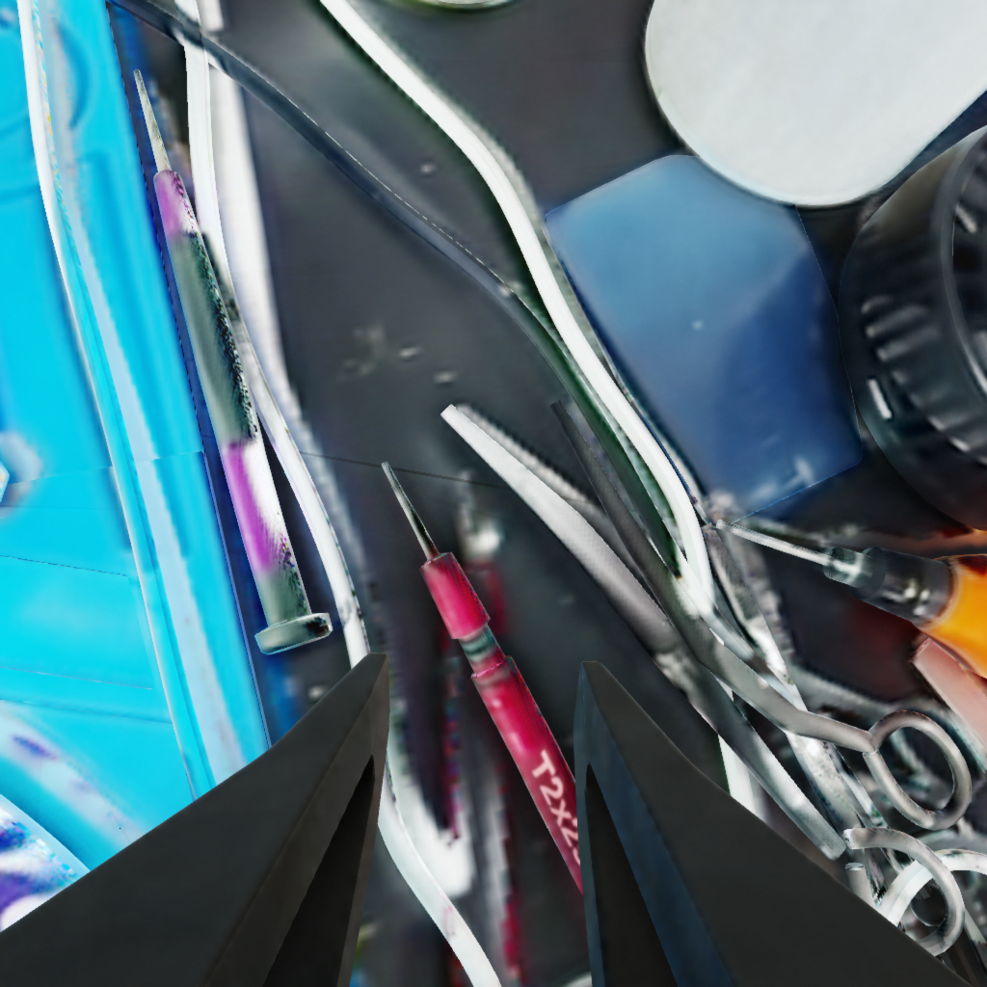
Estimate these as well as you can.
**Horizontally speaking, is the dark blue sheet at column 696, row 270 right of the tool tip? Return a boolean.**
true

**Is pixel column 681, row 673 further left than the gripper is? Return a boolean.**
false

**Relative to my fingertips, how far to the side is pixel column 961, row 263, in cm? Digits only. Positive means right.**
9.3

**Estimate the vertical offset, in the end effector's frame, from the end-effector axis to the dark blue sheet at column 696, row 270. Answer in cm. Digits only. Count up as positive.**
4.6

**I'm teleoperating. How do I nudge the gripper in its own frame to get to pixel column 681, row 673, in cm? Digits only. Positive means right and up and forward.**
3.8, -1.9, 2.6

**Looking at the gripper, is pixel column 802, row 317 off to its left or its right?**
right

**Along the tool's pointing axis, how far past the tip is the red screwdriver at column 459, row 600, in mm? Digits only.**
24

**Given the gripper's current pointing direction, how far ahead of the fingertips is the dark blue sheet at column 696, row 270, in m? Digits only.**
0.088

